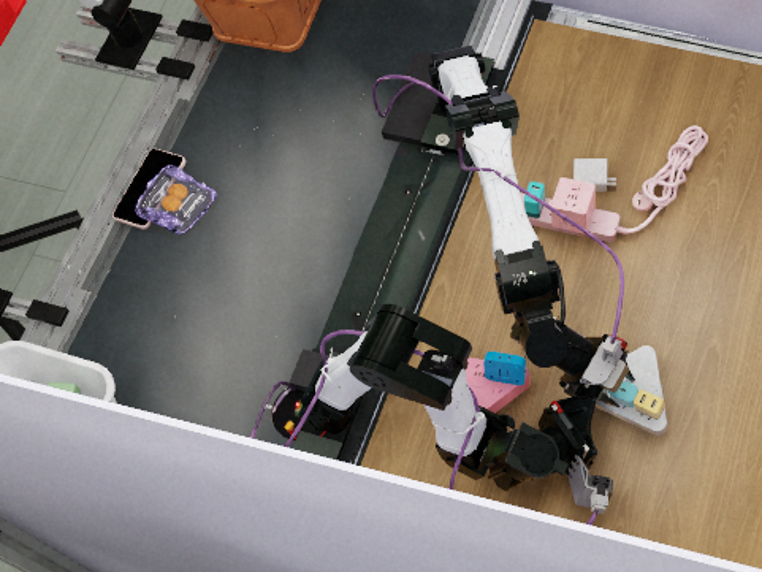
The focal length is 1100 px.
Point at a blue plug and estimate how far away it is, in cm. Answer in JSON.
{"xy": [504, 369], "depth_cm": 166.1}
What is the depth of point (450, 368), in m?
1.357
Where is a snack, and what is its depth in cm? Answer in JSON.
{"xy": [170, 198], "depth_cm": 186.8}
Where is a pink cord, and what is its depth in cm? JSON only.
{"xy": [639, 198], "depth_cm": 180.2}
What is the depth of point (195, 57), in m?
2.028
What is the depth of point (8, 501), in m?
1.209
